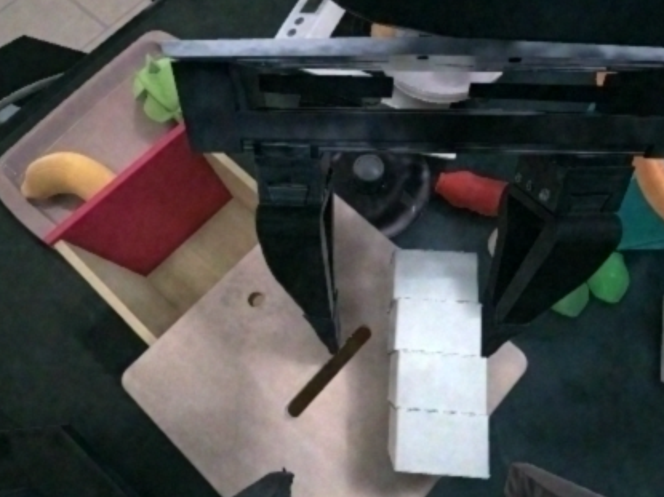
Of the white block seen at column 407, row 269 and the surface at column 149, row 99, the camera is farther from the surface at column 149, row 99.
From the viewpoint of this photo, the yellow banana seen at column 52, row 173 is 311 millimetres away.
Relative to the camera, the surface at column 53, row 122 sits at a depth of 362 millimetres.
From where the picture was taken, the surface at column 207, row 304 is about 181 millimetres away.
The yellow banana seen at column 52, row 173 and the white block seen at column 407, row 269 are 316 millimetres apart.
Looking through the camera, the surface at column 308, row 294 is about 127 millimetres away.
Between the surface at column 500, row 143 and the surface at column 370, row 13, the lens is nearest to the surface at column 370, row 13.
